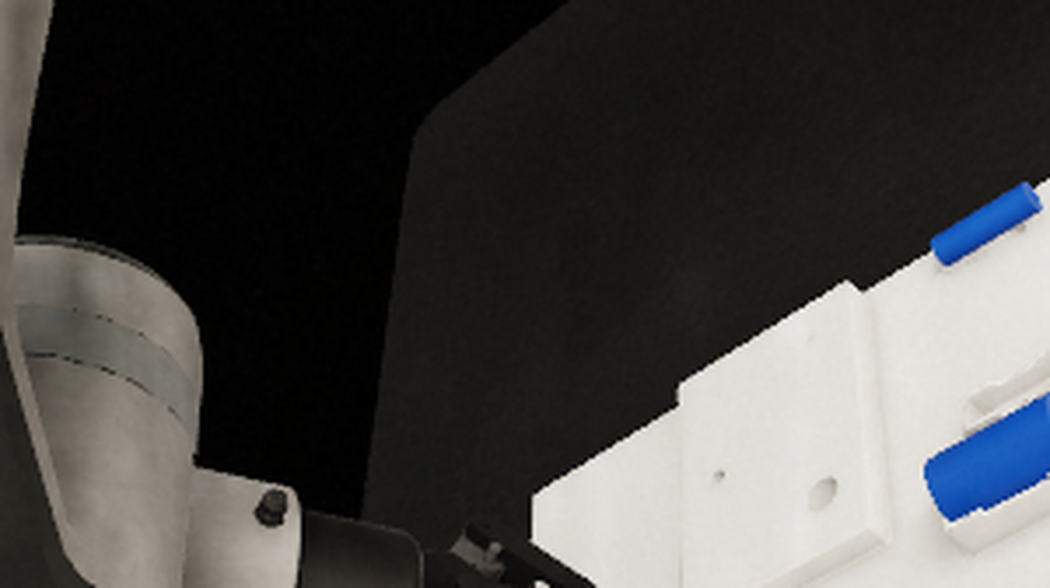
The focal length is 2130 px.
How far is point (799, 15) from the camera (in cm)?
118.3
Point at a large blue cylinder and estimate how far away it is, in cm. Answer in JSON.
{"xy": [964, 470], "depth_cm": 82.9}
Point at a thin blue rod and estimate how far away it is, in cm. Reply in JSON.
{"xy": [946, 250], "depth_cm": 94.4}
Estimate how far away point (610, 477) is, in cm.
106.4
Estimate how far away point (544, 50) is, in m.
1.399
